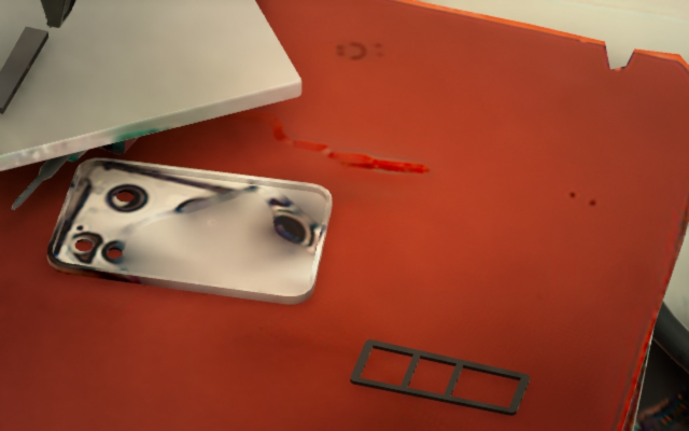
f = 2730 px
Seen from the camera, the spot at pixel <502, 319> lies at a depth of 630 millimetres.
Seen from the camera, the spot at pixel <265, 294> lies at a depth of 629 millimetres.
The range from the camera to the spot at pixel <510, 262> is 645 millimetres.
